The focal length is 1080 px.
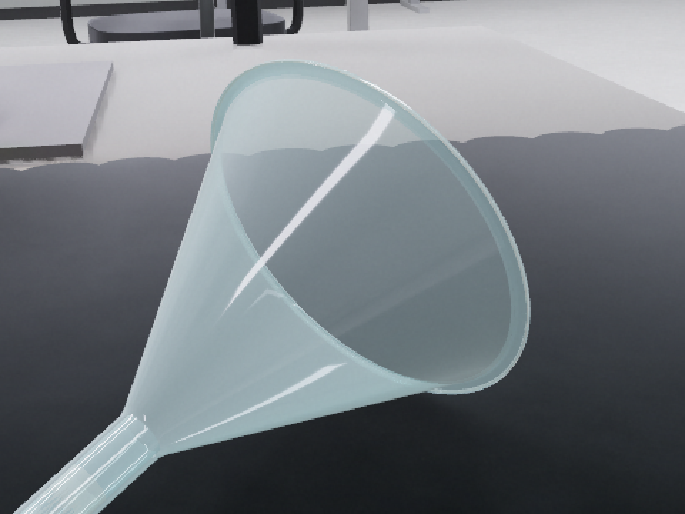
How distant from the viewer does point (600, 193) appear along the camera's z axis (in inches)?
17.16

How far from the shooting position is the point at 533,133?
0.548 metres

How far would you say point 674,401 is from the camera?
260 mm

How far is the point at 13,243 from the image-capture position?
394 millimetres

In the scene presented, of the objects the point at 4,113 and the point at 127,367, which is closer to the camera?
the point at 127,367

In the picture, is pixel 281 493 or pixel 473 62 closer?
pixel 281 493

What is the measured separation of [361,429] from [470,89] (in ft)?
1.479

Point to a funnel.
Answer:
(321, 219)

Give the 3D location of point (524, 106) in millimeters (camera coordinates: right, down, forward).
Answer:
(104, -86, 616)

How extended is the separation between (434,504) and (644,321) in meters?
0.115

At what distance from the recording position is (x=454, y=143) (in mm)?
527

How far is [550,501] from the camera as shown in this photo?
0.220 meters

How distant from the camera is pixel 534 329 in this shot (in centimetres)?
30.5

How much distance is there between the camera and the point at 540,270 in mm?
351

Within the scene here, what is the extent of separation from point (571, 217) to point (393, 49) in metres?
0.468

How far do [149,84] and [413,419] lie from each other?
0.510m

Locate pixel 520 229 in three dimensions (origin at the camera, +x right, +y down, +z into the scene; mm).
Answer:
(65, -10, 394)

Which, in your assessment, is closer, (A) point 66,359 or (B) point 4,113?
(A) point 66,359
